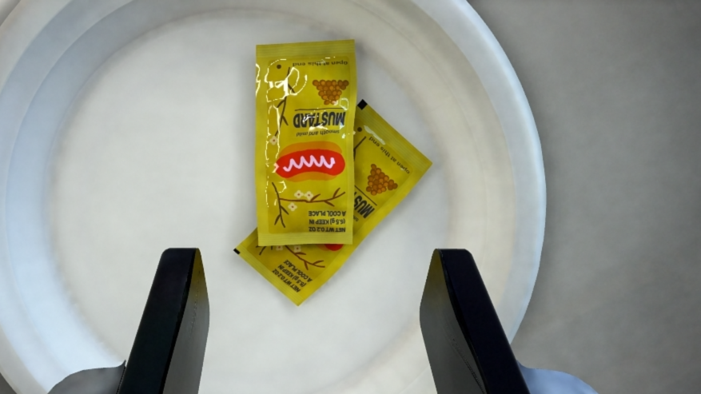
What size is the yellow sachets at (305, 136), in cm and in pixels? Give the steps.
Physical size ≈ 7.7 cm
Endpoints: (305, 243), (306, 42)
Apparent size = √((306 − 305)² + (243 − 42)²) = 201 px
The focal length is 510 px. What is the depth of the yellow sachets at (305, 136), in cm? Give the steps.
Depth = focal length × physical size ÷ apparent size = 510 × 7.7 ÷ 201 = 19.5 cm
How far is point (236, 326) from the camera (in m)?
0.218
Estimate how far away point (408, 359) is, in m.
0.211
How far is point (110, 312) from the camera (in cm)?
21.7
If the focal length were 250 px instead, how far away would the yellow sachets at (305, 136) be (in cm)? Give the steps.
Depth = focal length × physical size ÷ apparent size = 250 × 7.7 ÷ 201 = 9.6 cm
